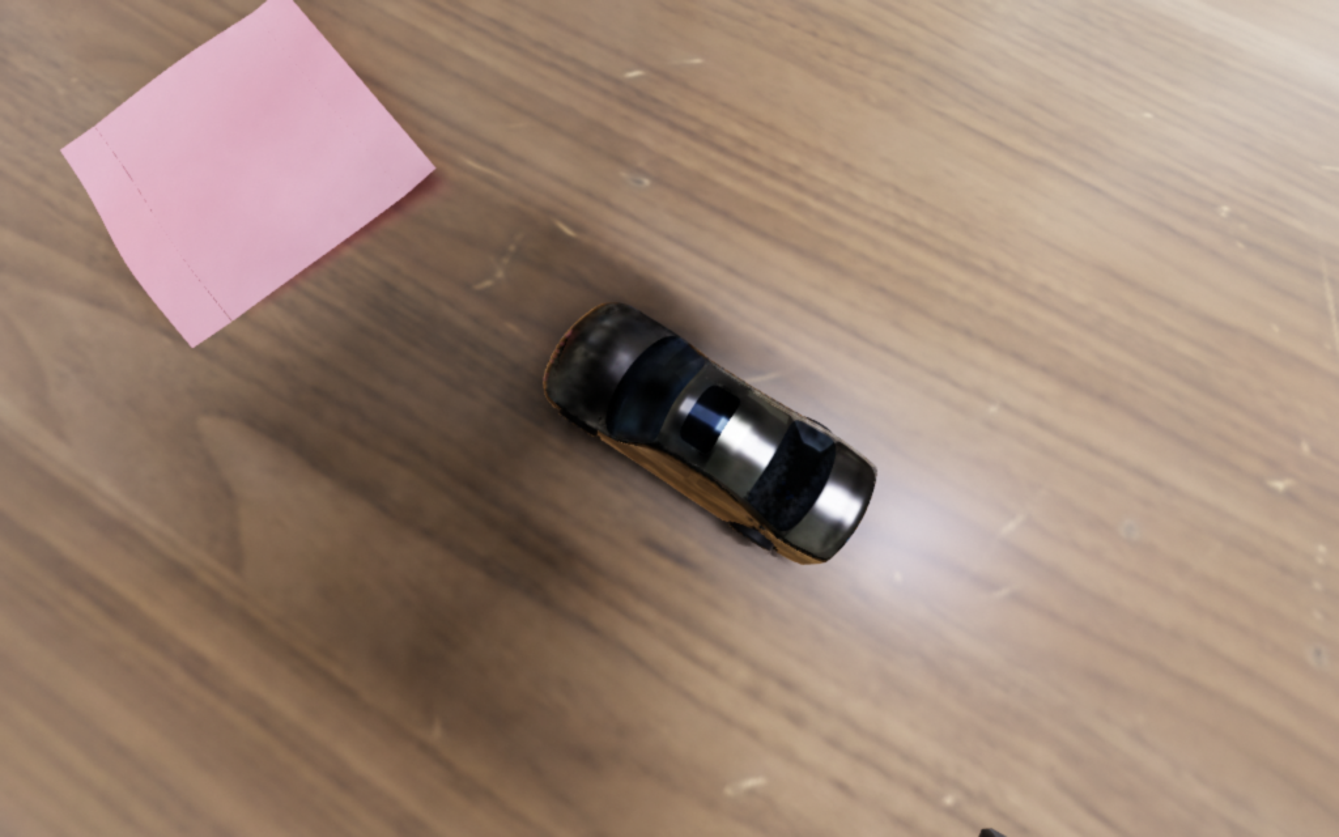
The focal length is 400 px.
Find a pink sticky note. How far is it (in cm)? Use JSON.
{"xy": [260, 170], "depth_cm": 10.9}
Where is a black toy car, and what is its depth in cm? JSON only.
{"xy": [685, 391], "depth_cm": 7.8}
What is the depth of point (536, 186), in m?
0.11
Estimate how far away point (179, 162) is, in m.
0.11
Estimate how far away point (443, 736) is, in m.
0.09
